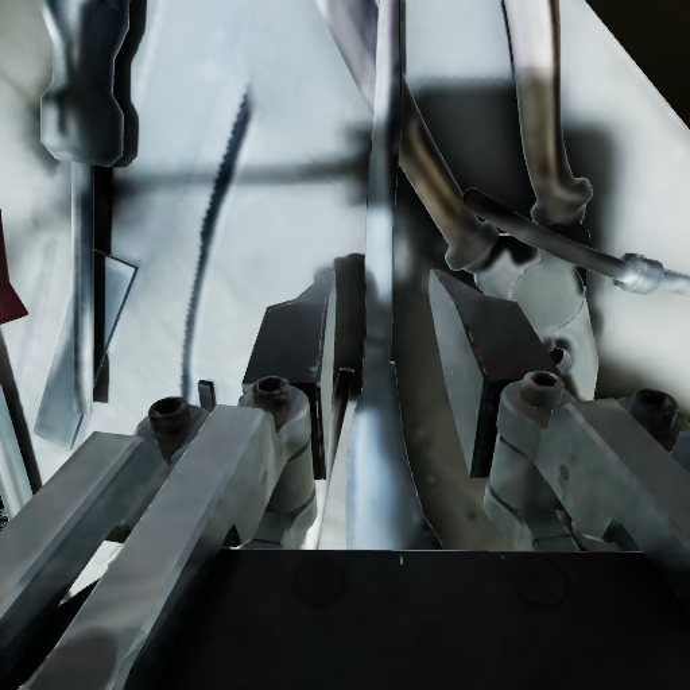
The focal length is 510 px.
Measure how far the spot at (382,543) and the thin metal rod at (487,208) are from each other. 121 mm
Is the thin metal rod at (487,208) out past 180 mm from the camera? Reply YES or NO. NO
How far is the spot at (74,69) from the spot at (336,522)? 163 mm
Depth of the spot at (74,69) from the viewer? 133 mm
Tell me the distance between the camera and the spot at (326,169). 155 mm
